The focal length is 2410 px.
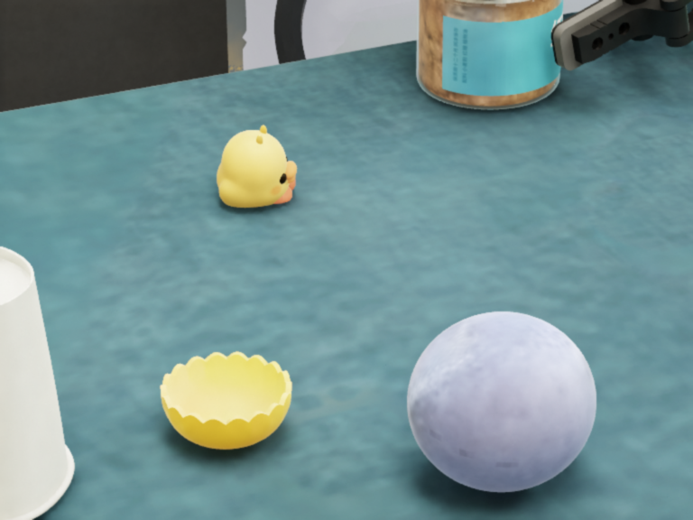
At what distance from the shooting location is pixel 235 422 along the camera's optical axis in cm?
83.8

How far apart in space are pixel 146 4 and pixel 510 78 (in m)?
0.274

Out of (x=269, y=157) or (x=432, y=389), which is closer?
(x=432, y=389)

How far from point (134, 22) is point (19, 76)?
0.225ft

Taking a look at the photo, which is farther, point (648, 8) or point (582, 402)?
point (648, 8)

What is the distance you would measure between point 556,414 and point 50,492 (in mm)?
176

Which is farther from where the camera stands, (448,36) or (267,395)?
(448,36)

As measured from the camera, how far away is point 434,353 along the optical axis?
0.812m

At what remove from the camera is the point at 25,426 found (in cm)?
80.7

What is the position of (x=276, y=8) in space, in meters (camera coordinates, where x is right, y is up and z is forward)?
(-0.040, 0.142, 1.361)

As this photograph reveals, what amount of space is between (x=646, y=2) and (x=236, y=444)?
353mm

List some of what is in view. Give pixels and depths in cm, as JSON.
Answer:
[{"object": "small yellow duck", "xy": [254, 181], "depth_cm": 101.2}, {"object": "yellow scalloped shell", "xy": [200, 394], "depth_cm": 87.6}, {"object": "purple ball", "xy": [470, 388], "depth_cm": 79.7}]

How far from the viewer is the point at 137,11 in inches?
50.97

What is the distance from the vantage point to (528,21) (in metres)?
1.088

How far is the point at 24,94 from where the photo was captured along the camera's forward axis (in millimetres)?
1297

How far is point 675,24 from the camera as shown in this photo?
1.086 meters

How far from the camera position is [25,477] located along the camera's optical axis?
31.99 inches

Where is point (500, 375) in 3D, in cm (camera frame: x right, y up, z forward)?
(5.1, -3.8, 79.6)
